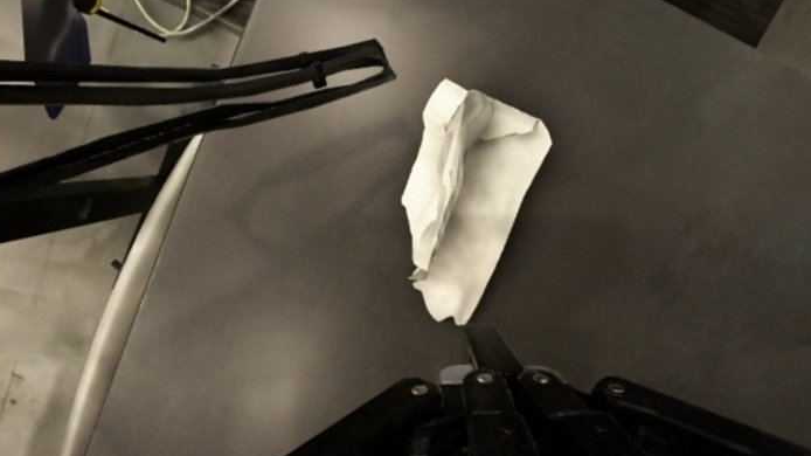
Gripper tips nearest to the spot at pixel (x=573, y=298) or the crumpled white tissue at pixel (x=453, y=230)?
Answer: the crumpled white tissue at pixel (x=453, y=230)
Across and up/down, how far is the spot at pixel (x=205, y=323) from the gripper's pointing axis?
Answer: left: 5.7 in / down: 1.0 in
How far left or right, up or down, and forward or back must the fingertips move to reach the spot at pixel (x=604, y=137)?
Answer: right: 3.3 in / up: 3.3 in / forward: 3.6 in
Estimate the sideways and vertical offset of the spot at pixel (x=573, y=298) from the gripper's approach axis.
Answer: right: 2.9 in / down: 0.4 in
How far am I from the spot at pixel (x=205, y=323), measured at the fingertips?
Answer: 6.9 in
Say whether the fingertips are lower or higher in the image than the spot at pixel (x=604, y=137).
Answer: lower
